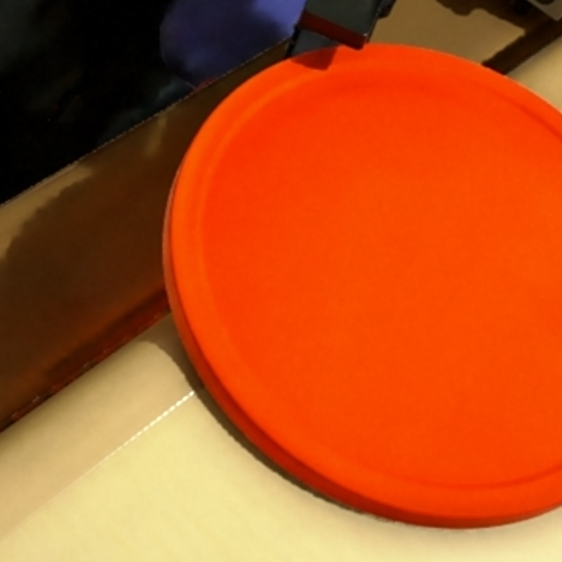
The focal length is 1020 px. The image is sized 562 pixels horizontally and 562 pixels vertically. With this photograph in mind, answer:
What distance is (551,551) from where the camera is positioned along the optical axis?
284 millimetres

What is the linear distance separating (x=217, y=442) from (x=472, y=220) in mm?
107

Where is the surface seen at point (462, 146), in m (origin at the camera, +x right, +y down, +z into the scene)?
(0.058, -0.043, 0.330)

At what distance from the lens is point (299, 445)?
0.881 feet

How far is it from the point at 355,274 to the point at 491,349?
4.5 centimetres

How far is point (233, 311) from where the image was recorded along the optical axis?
283 millimetres

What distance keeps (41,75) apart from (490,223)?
328 mm

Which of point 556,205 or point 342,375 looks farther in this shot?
point 556,205

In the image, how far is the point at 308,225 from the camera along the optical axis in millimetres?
302

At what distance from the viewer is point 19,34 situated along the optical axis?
54.5cm

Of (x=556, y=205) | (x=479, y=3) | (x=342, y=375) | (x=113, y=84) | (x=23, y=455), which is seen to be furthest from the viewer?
(x=113, y=84)

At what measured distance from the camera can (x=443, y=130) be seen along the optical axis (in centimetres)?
33.1

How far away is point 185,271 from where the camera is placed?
28.3 cm

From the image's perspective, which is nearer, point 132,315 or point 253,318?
point 253,318

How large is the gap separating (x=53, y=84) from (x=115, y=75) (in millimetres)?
35

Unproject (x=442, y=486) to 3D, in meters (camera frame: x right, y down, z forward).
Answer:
(0.043, 0.055, 0.274)

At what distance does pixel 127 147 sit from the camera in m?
0.41
